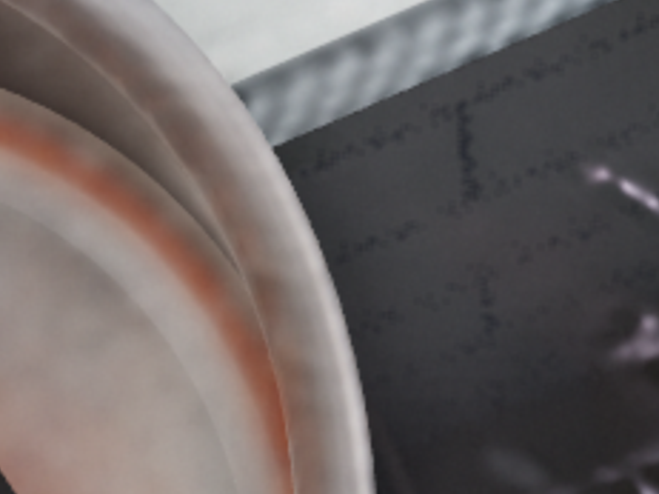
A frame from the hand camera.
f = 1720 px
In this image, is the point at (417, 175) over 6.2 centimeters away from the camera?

yes

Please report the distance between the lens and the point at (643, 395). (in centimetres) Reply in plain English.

The camera is 11.9 centimeters from the point at (643, 395).

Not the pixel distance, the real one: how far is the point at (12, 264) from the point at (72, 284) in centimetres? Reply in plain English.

Roughly 0.5 centimeters in a straight line.

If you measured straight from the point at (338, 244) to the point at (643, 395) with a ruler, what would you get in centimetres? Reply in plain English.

Somewhere around 2.4 centimeters.

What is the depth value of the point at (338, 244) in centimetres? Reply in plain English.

Close to 12.6 centimeters.

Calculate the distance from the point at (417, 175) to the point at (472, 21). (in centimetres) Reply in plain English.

They're about 1.3 centimeters apart.

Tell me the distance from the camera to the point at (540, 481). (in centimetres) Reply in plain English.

11.8 centimeters.

